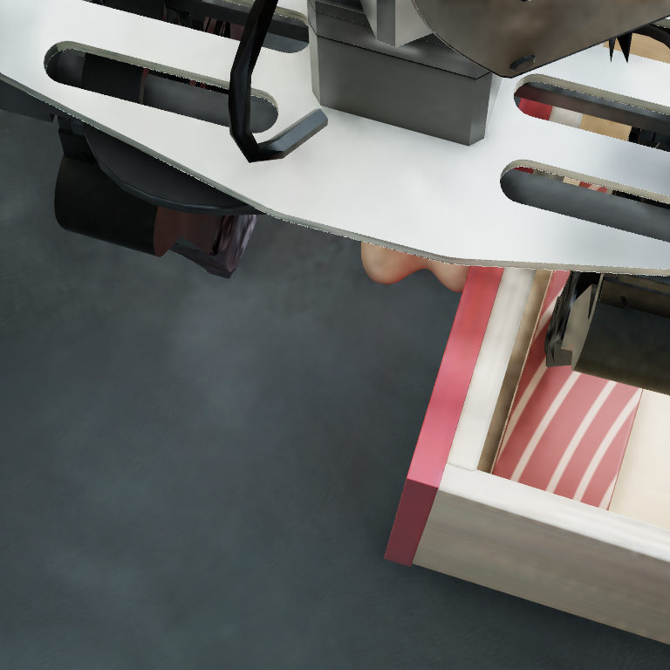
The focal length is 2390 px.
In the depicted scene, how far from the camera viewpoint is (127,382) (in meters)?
0.521

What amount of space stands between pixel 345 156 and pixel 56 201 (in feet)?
0.221

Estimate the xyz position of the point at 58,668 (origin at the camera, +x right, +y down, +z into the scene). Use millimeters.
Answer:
(-58, 70, 505)

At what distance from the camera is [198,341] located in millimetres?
523

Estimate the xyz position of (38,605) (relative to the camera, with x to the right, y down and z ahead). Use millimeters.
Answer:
(-63, 58, 508)

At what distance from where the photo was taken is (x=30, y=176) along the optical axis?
0.531 metres

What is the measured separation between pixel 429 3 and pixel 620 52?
0.103m

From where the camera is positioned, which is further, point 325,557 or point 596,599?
point 325,557

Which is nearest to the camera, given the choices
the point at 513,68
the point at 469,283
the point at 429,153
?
the point at 513,68

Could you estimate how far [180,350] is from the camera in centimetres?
52.3

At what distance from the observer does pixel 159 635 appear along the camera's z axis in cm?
50.7

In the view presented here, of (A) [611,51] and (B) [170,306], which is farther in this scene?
(B) [170,306]

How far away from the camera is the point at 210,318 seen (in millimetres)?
525

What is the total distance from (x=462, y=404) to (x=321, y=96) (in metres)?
0.067

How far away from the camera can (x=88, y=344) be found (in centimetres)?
52.2

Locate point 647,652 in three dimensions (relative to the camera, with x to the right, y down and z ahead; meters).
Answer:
(0.067, 0.068, 0.510)

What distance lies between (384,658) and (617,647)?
0.050 m

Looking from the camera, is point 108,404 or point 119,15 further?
point 108,404

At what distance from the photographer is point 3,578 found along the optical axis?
0.509 m

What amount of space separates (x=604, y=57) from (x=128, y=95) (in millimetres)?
79

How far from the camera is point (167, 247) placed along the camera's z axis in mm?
440

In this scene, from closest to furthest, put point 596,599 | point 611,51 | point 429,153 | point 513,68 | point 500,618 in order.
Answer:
point 513,68 → point 611,51 → point 429,153 → point 596,599 → point 500,618
